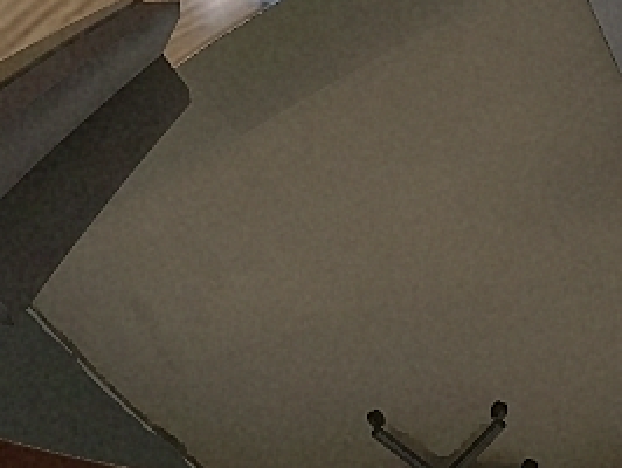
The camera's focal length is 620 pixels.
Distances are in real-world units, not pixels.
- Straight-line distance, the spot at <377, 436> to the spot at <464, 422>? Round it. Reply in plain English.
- Around 0.3 meters, point to point.
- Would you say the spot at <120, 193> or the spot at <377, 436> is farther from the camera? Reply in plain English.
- The spot at <377, 436> is further.
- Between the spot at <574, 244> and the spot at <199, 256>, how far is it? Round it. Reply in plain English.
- About 0.9 meters apart.
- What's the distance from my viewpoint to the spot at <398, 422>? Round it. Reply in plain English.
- 1.9 meters or so.
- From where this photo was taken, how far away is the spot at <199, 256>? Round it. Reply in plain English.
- It's roughly 1.5 meters from the lens.
